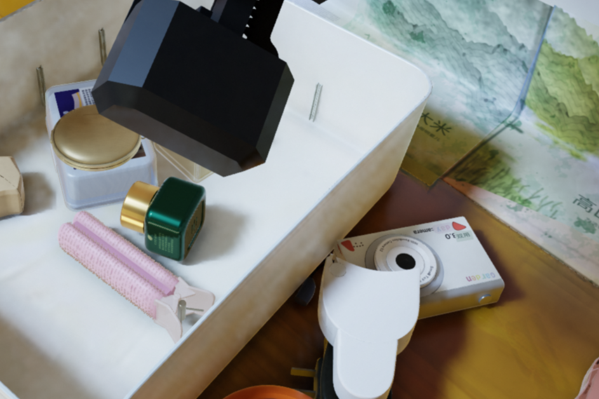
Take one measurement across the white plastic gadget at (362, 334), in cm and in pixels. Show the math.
Real span ≈ 4.8 cm
Opposite edges: (320, 328), (408, 342)
Apparent span = sqrt((408 - 320)^2 + (342 - 328)^2) = 89 px
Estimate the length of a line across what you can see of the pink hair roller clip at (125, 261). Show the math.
Real span ≈ 9.4 cm
Opposite edges: (73, 218), (189, 314)
Apparent span = sqrt((189 - 73)^2 + (314 - 218)^2) = 151 px
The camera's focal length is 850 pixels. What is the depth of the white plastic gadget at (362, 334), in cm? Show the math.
Distance = focal length * real span / apparent span = 850 * 4.8 / 89 = 45.8 cm
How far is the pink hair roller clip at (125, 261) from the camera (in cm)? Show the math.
Distance = focal length * real span / apparent span = 850 * 9.4 / 151 = 52.9 cm
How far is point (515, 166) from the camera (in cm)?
62.5
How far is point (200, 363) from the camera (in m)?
0.43
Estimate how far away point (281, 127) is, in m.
0.63
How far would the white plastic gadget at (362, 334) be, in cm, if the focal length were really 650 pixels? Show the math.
Distance = focal length * real span / apparent span = 650 * 4.8 / 89 = 35.1 cm
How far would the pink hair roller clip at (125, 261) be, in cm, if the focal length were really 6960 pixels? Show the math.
Distance = focal length * real span / apparent span = 6960 * 9.4 / 151 = 433.3 cm
